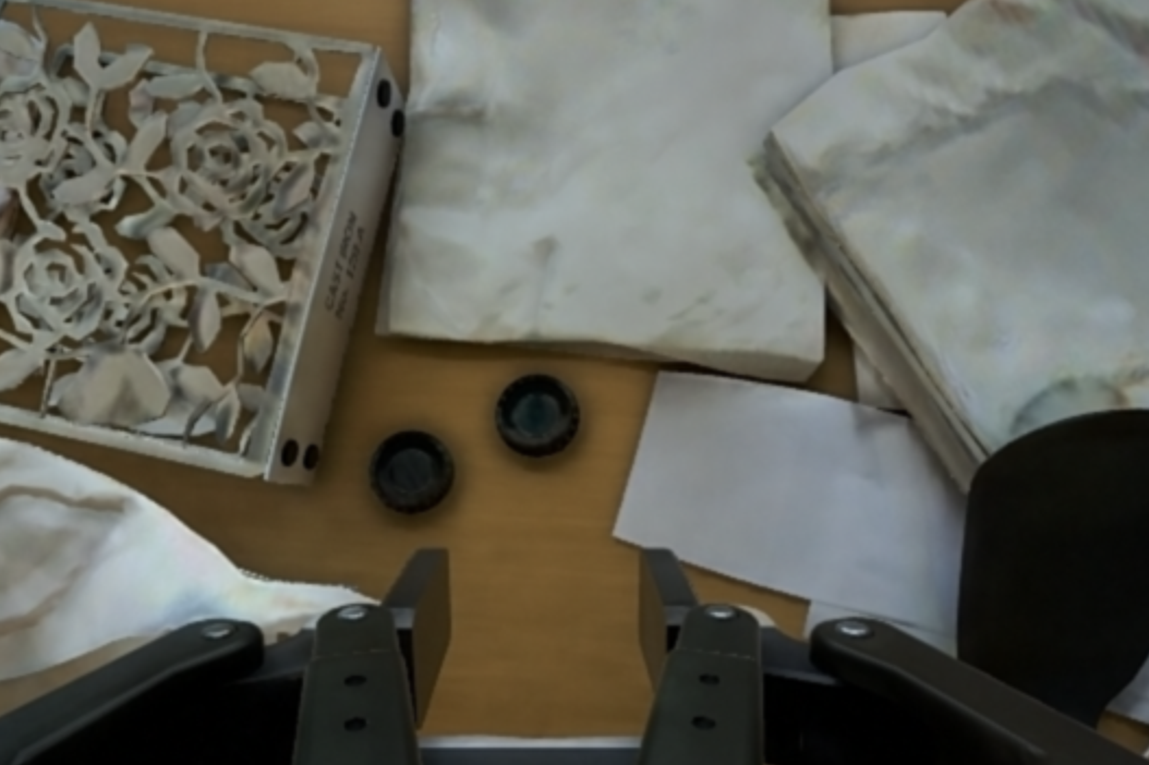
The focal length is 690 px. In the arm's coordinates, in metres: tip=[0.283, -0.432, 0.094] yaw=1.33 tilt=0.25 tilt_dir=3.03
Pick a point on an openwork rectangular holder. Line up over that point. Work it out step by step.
Openwork rectangular holder: at (288, 436)
Going straight down, the gripper lands at: (559, 557)
Offset right in the image: about -0.091 m
Offset up in the image: about 0.044 m
Image right, in the arm's axes = (cos(yaw), sin(yaw)) = (cos(1.33), sin(1.33)) = (0.238, 0.971)
Image up, in the arm's axes = (-sin(yaw), cos(yaw)) = (-0.971, 0.238)
Move = offset right * image right + offset up * image up = -0.091 * (0.238, 0.971) + 0.044 * (-0.971, 0.238) = (-0.064, -0.078) m
Target = tip + move = (0.283, -0.432) + (-0.064, -0.078) = (0.219, -0.510) m
Length of the move = sqrt((-0.064)^2 + (-0.078)^2) = 0.101 m
Lined up already (within 0.02 m)? 0.101 >= 0.02, so no
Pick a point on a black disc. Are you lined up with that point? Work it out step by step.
Black disc: at (539, 413)
Going straight down, the gripper lands at: (559, 557)
Offset right in the image: about -0.007 m
Offset up in the image: about 0.055 m
Image right, in the arm's axes = (cos(yaw), sin(yaw)) = (cos(1.33), sin(1.33)) = (0.238, 0.971)
Image up, in the arm's axes = (-sin(yaw), cos(yaw)) = (-0.971, 0.238)
Move = offset right * image right + offset up * image up = -0.007 * (0.238, 0.971) + 0.055 * (-0.971, 0.238) = (-0.055, 0.006) m
Target = tip + move = (0.283, -0.432) + (-0.055, 0.006) = (0.228, -0.426) m
Length of the move = sqrt((-0.055)^2 + 0.006^2) = 0.055 m
Lined up (within 0.02 m)? 0.055 >= 0.02, so no
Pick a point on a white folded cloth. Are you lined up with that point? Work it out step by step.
White folded cloth: at (1106, 166)
Going straight down, the gripper lands at: (559, 557)
Offset right in the image: about 0.199 m
Offset up in the image: about 0.141 m
Image right, in the arm's axes = (cos(yaw), sin(yaw)) = (cos(1.33), sin(1.33)) = (0.238, 0.971)
Image up, in the arm's axes = (-sin(yaw), cos(yaw)) = (-0.971, 0.238)
Move = offset right * image right + offset up * image up = 0.199 * (0.238, 0.971) + 0.141 * (-0.971, 0.238) = (-0.090, 0.227) m
Target = tip + move = (0.283, -0.432) + (-0.090, 0.227) = (0.193, -0.205) m
Length of the move = sqrt((-0.090)^2 + 0.227^2) = 0.244 m
Lined up (within 0.02 m)? 0.244 >= 0.02, so no
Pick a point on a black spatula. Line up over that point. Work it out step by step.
Black spatula: at (1104, 578)
Going straight down, the gripper lands at: (559, 557)
Offset right in the image: about 0.184 m
Offset up in the image: about -0.005 m
Image right, in the arm's axes = (cos(yaw), sin(yaw)) = (cos(1.33), sin(1.33)) = (0.238, 0.971)
Image up, in the arm's axes = (-sin(yaw), cos(yaw)) = (-0.971, 0.238)
Move = offset right * image right + offset up * image up = 0.184 * (0.238, 0.971) + (-0.005) * (-0.971, 0.238) = (0.049, 0.177) m
Target = tip + move = (0.283, -0.432) + (0.049, 0.177) = (0.332, -0.255) m
Length of the move = sqrt(0.049^2 + 0.177^2) = 0.184 m
Lined up already (within 0.02 m)? 0.184 >= 0.02, so no
